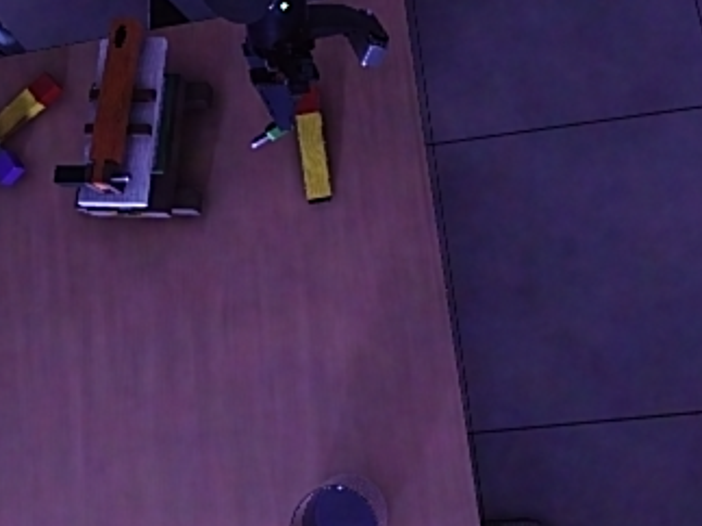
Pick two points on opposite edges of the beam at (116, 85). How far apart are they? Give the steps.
Actual size: about 18.9 cm
Opposite edges: (100, 189), (127, 17)
Size in pixels = sqrt((127 - 100)^2 + (189 - 17)^2) = 174 px
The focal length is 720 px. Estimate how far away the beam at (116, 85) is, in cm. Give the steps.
Depth = focal length * actual size / size in pixels = 720 * 18.9 / 174 = 78.2 cm
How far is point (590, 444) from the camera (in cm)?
137.0
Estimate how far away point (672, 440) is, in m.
1.350
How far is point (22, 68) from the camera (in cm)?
88.4
